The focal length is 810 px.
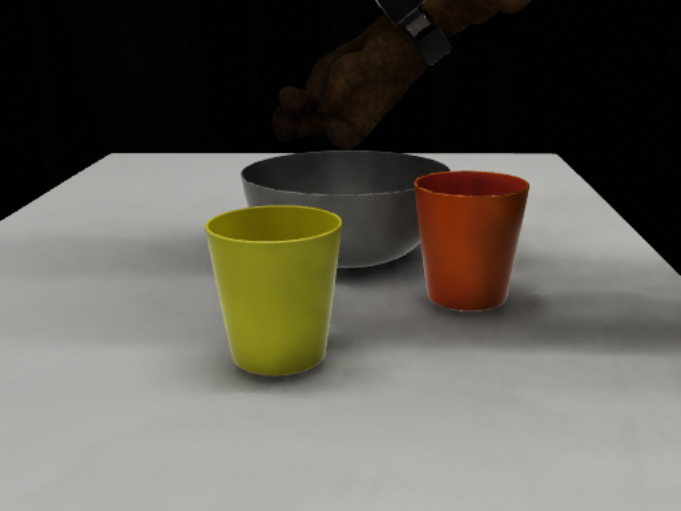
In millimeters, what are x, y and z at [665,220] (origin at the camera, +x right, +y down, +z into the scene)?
(530, -57, 1319)

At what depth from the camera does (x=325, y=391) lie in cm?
44.3

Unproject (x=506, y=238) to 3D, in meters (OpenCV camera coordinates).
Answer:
(0.108, -0.011, 0.528)

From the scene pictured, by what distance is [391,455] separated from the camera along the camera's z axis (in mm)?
381

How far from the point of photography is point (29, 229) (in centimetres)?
75.9

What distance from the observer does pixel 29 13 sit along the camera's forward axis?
1.261 metres

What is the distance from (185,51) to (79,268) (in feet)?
2.246

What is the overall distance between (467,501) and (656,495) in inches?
3.22

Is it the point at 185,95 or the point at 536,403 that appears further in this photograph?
the point at 185,95

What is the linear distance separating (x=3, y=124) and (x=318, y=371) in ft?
3.378

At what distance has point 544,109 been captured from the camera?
1274 mm

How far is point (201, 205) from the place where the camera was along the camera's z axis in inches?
32.95

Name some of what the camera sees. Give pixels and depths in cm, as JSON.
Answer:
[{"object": "brown plush animal", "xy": [383, 51], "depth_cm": 59.8}, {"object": "orange cup", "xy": [463, 266], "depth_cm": 53.1}, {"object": "yellow cup", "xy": [256, 260], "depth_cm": 42.4}]

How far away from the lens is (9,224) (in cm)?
77.7

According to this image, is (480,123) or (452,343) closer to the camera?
(452,343)

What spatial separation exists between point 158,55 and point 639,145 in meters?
0.772

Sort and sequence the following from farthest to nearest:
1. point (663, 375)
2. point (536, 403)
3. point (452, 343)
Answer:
1. point (452, 343)
2. point (663, 375)
3. point (536, 403)

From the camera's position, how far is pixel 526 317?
540 mm
